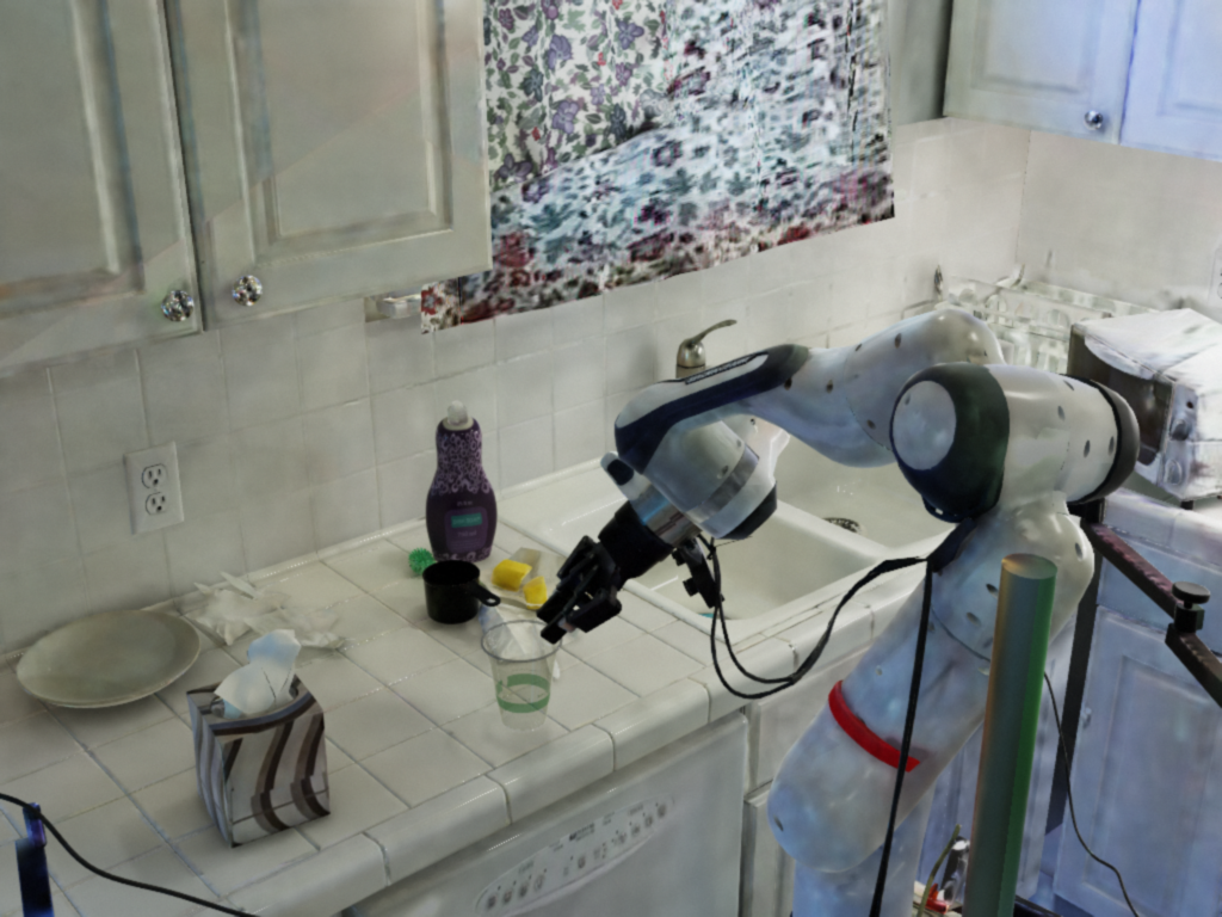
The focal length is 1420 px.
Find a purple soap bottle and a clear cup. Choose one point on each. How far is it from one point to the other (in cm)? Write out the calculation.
Purple soap bottle: at (468, 486), depth ≈ 202.1 cm
Clear cup: at (530, 694), depth ≈ 163.8 cm
Difference across the image ≈ 25.6 cm
Depth difference = 202.1 - 163.8 = 38.3 cm
Total distance = √(difference across the image² + depth difference²) = √(25.6² + 38.3²) = 46.1 cm
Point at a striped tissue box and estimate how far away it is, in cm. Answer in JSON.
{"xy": [277, 770], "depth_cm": 146.6}
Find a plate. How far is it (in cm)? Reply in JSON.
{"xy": [93, 645], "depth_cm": 182.5}
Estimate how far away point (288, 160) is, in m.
1.52
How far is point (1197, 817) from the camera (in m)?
2.34
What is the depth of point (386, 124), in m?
1.58
